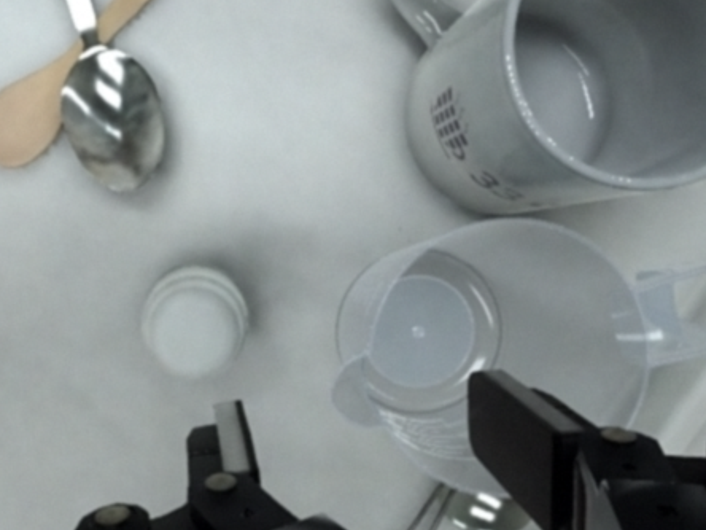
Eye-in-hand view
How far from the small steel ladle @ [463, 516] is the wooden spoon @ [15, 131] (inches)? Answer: ~9.6 in
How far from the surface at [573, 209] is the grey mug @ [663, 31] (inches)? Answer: ~2.9 in
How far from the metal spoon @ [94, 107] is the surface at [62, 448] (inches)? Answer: ~5.5 in
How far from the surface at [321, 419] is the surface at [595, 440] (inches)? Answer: ~6.8 in
